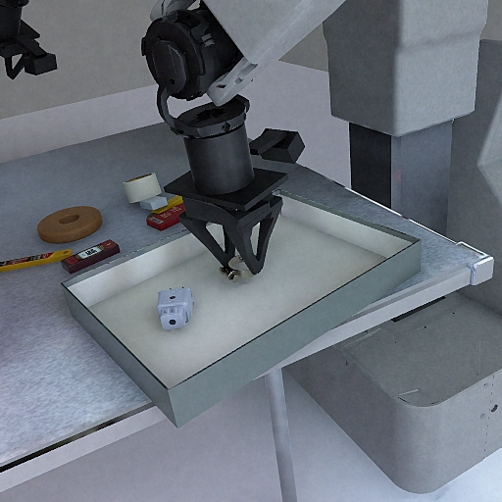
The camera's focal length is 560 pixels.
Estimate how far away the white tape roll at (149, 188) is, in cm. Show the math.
Real size ≈ 4.6 cm
Opposite edges: (126, 193), (157, 182)
Size in the image = sqrt((157 - 126)^2 + (193 - 182)^2) = 33 px
Distance = focal length * real size / size in the image = 560 * 4.6 / 33 = 78.1 cm
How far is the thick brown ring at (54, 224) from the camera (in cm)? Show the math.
Real size ≈ 8.6 cm
Opposite edges: (37, 233), (102, 216)
Size in the image = sqrt((102 - 37)^2 + (233 - 216)^2) = 67 px
Distance = focal length * real size / size in the image = 560 * 8.6 / 67 = 71.9 cm
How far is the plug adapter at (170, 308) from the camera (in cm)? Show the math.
Real size ≈ 3.3 cm
Opposite edges: (157, 310), (191, 307)
Size in the image = sqrt((191 - 157)^2 + (310 - 307)^2) = 34 px
Distance = focal length * real size / size in the image = 560 * 3.3 / 34 = 54.4 cm
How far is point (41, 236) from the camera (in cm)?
72.8
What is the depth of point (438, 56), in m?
0.768
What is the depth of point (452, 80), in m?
0.797
